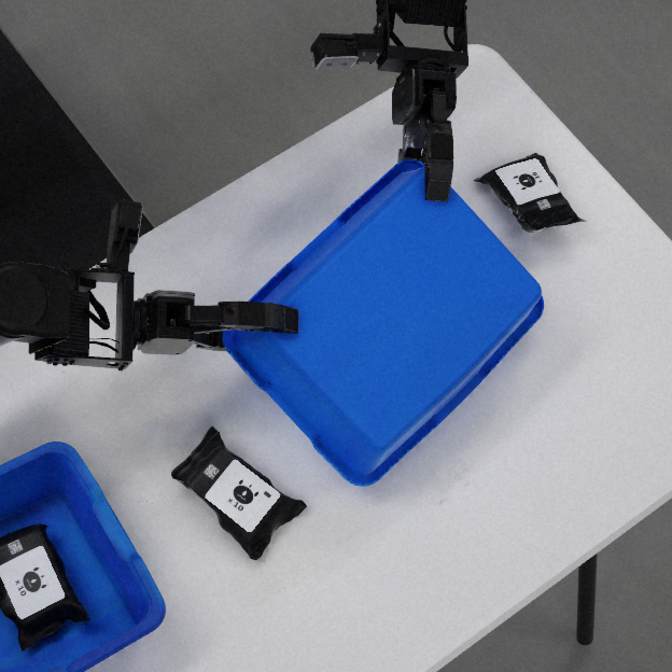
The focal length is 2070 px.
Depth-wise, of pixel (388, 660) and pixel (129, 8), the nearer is pixel (388, 660).
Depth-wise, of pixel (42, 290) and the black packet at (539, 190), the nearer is pixel (42, 290).
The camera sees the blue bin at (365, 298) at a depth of 221 centimetres.
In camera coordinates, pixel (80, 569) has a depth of 222 centimetres.
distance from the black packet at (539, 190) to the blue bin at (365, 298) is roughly 31 centimetres
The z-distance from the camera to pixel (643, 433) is 232 centimetres.
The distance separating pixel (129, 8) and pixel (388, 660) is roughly 159 centimetres.
